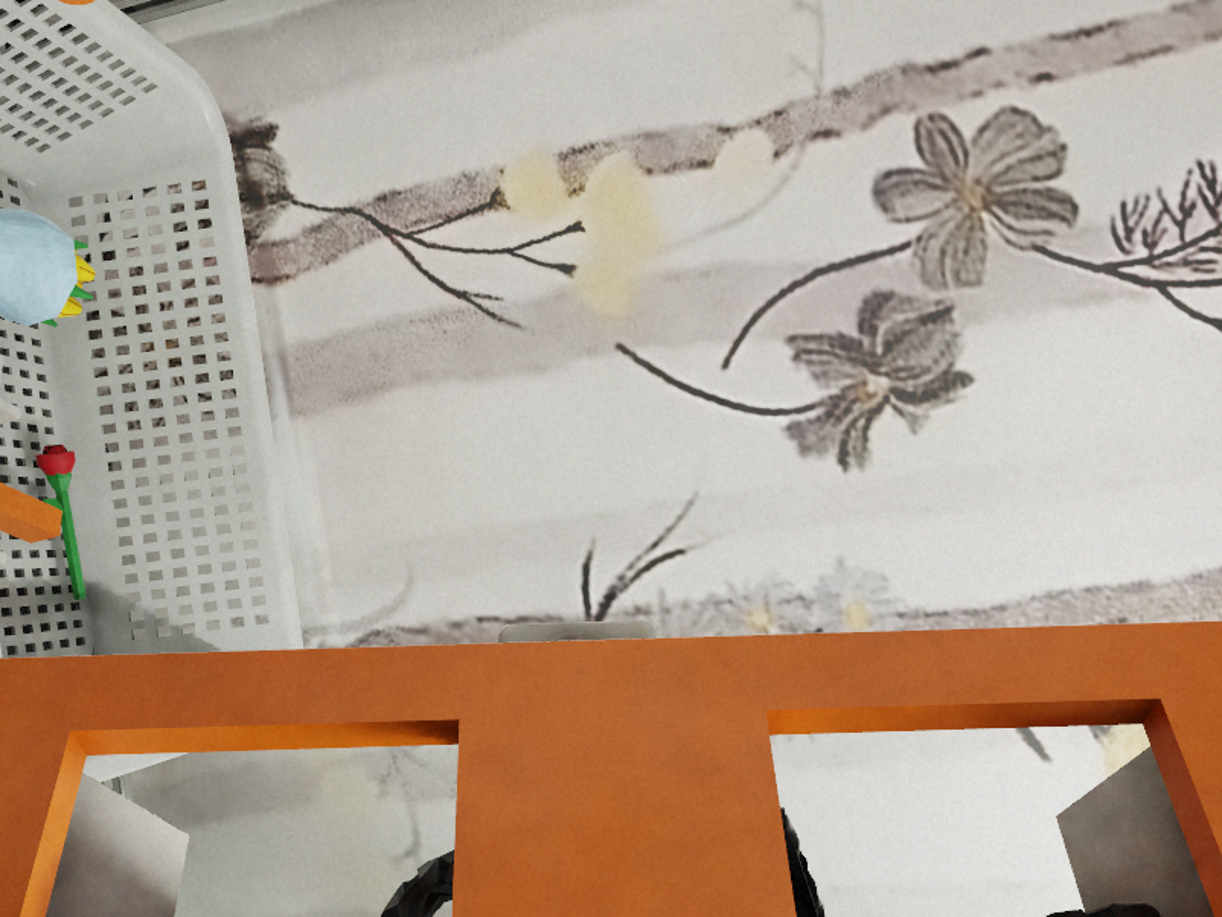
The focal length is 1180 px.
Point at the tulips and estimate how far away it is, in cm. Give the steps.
Location: (44, 277)
Endpoints: (9, 321), (17, 210)
Size in pixels = √((17 − 9)² + (321 − 210)²) = 111 px
Actual size ≈ 5.3 cm
Distance from the camera = focal length × actual size ÷ size in pixels = 1180 × 5.3 ÷ 111 = 56.3 cm
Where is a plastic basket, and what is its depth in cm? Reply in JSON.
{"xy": [95, 157], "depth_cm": 65.0}
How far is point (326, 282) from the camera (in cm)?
70.3
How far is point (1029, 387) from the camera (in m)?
0.629
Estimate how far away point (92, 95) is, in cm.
60.3
